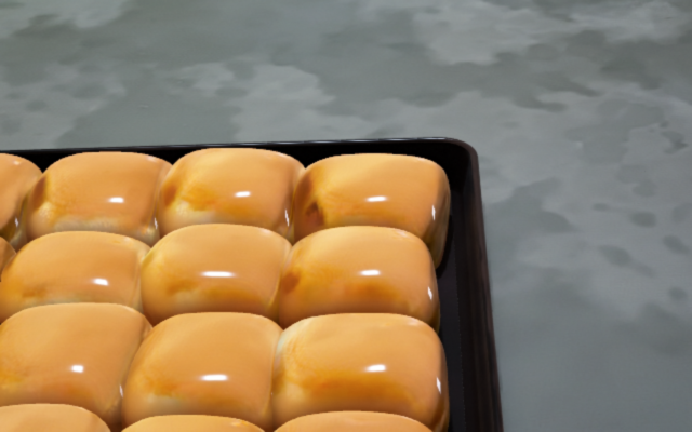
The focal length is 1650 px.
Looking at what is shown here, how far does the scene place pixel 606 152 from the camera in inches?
43.98

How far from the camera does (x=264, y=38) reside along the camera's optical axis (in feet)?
4.275

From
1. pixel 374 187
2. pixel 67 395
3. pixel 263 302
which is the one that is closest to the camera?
pixel 67 395

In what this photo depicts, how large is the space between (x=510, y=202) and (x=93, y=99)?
0.343 metres

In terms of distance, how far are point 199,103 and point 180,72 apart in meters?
0.056

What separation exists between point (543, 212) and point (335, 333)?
24.5cm

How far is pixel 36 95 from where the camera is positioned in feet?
4.055

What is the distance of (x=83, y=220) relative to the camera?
99.2 cm

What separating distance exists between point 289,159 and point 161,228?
0.094m

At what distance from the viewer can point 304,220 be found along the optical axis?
0.986m

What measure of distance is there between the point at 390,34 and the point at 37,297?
1.552 feet

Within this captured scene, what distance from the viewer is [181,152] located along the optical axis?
1083 mm

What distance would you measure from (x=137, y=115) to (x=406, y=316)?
392 mm

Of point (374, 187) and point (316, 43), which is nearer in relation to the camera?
point (374, 187)

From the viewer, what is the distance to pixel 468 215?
1.025 meters

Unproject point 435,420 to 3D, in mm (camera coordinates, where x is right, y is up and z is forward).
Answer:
(45, -103, 825)

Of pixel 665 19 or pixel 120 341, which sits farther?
pixel 665 19

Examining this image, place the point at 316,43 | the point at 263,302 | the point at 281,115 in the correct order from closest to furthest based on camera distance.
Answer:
the point at 263,302, the point at 281,115, the point at 316,43

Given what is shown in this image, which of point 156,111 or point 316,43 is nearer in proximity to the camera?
point 156,111

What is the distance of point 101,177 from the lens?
101.2 cm

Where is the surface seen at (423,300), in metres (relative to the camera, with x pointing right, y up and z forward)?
(0.042, -0.046, 0.900)

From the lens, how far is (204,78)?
1247 mm

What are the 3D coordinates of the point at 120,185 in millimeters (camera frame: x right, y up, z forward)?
(-137, 19, 1006)
